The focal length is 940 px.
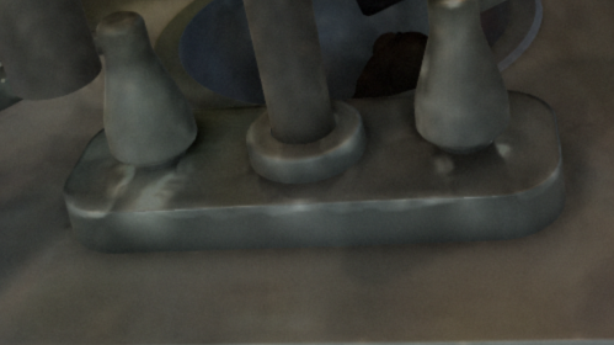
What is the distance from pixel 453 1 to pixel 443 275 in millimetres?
76

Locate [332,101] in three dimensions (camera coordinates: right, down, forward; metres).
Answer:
(0.008, -0.023, 0.302)

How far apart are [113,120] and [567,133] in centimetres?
14.7

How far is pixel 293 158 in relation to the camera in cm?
27.9

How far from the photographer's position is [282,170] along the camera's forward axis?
28.2 centimetres

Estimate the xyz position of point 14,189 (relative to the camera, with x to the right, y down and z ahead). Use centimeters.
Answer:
(-10.3, 0.6, 33.6)

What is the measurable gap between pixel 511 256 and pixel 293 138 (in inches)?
2.88

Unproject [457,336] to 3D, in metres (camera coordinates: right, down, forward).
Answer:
(0.039, 0.042, 0.243)

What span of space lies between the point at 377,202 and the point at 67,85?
0.348ft

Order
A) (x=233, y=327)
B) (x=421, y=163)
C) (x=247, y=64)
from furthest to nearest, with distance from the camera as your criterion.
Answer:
(x=247, y=64) → (x=421, y=163) → (x=233, y=327)

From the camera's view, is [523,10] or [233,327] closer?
[233,327]

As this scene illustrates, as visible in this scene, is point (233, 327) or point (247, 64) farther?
point (247, 64)

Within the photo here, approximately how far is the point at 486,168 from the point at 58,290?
0.436ft

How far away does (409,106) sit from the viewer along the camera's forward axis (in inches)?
12.15

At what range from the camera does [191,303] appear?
0.271 m

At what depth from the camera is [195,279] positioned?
0.279m

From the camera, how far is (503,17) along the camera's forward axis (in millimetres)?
410

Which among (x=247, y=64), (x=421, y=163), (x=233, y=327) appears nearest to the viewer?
(x=233, y=327)

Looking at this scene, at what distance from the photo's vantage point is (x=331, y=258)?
27.7 cm

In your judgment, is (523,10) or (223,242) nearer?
(223,242)

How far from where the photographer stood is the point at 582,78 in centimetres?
33.6

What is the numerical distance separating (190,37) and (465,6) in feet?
0.634

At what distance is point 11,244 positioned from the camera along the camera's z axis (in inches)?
12.15
